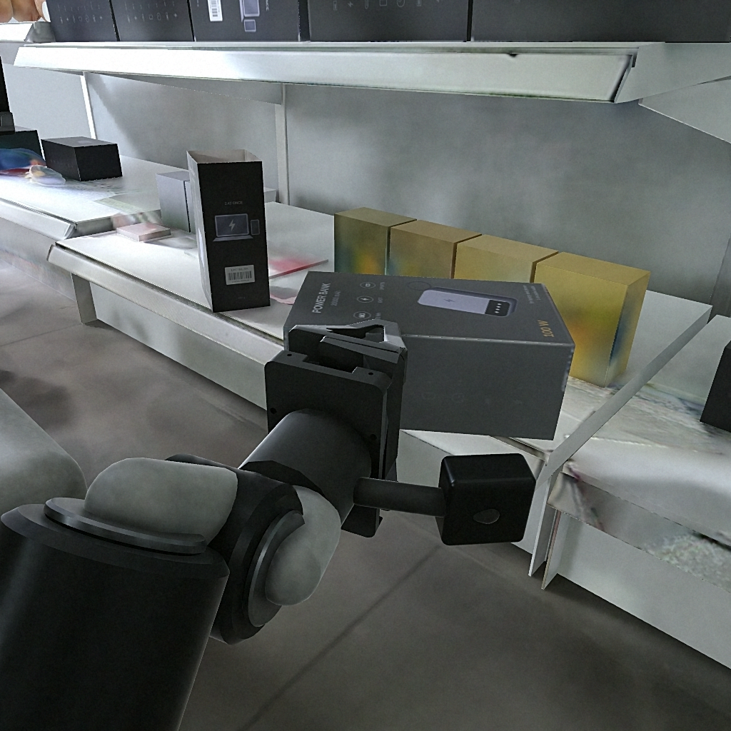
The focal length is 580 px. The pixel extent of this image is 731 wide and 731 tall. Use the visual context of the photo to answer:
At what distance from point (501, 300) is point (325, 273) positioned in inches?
5.20

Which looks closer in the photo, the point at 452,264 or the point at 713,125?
the point at 713,125

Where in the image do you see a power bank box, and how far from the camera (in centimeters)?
[235,194], 67.3 centimeters

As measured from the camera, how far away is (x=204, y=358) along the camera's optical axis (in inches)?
34.37

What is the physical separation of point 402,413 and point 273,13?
43.8 centimetres

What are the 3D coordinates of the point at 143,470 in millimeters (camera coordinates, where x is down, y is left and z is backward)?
(30, 63, -165)

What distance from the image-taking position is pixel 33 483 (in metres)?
0.39

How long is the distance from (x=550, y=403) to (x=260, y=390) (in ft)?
1.65

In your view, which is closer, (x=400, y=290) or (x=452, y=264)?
(x=400, y=290)

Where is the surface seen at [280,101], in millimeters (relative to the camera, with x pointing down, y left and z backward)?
(-550, 176, -1216)

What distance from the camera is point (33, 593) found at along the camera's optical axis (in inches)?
5.35

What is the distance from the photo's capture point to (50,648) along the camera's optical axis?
0.438 feet

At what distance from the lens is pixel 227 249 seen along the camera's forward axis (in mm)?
697

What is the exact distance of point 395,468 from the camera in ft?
1.18

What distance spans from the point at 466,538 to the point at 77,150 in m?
1.34

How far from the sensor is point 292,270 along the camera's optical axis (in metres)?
0.87

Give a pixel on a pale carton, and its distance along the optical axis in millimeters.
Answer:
(174, 183), 1032 millimeters

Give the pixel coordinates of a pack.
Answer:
(93, 158)

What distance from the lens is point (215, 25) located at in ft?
2.09

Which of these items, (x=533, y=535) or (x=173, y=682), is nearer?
(x=173, y=682)
